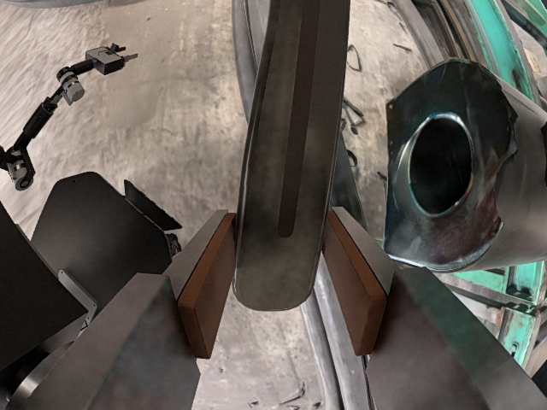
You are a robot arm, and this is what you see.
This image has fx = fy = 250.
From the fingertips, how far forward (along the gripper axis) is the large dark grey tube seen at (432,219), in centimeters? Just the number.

6

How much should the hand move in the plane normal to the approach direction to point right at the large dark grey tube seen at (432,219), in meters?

0.11 right, then 0.02 down

